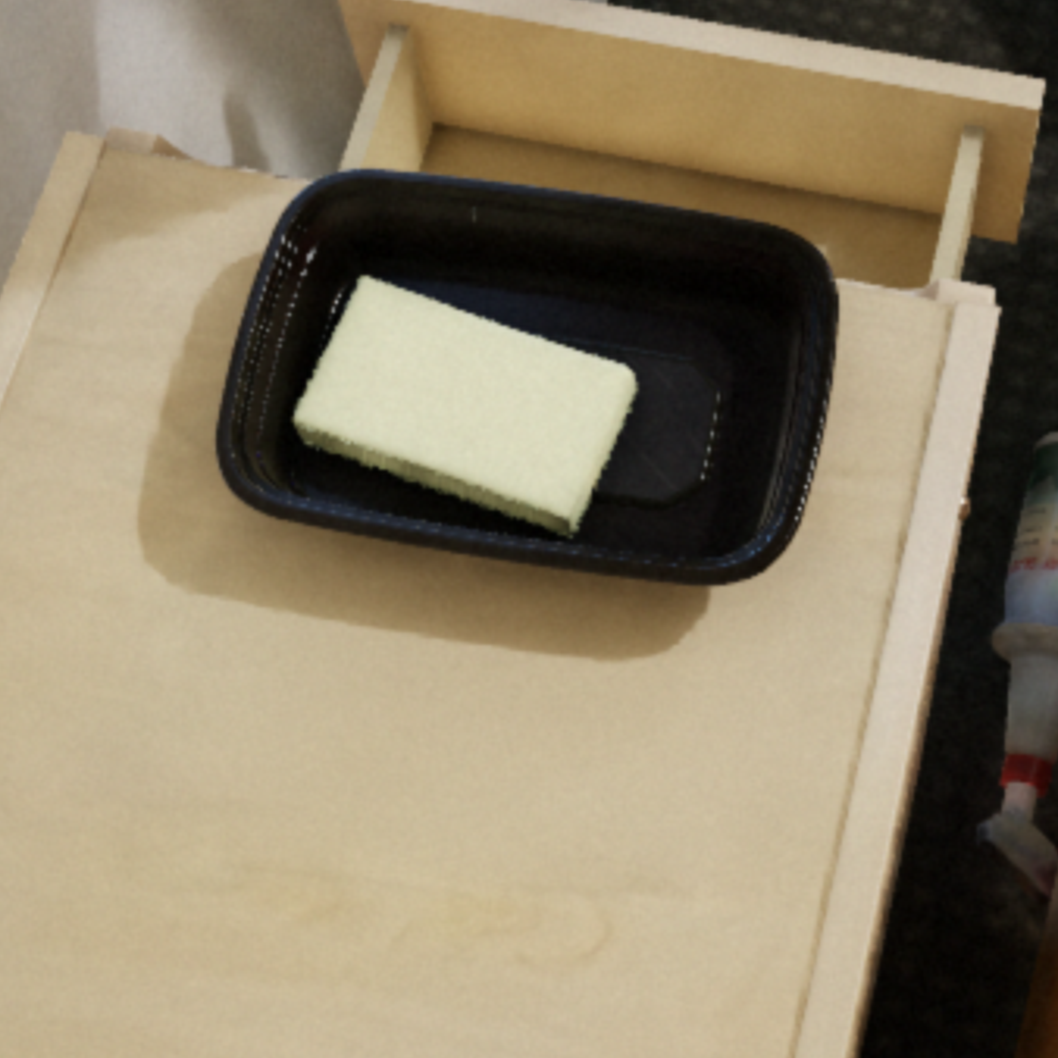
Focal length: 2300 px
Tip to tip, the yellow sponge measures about 4.6 inches.
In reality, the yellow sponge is 2.7 inches wide.
